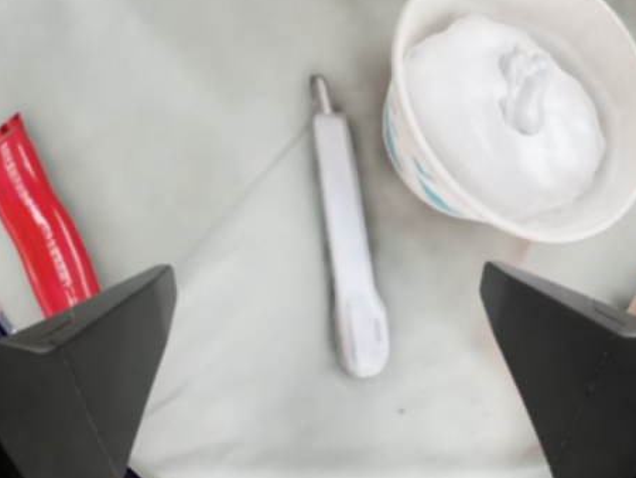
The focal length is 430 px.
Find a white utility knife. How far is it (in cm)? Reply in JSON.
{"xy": [337, 157], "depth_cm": 19.4}
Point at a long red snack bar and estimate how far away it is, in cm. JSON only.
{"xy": [4, 156], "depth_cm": 18.2}
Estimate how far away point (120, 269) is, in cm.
20.7
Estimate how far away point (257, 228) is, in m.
0.206
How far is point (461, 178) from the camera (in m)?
0.154
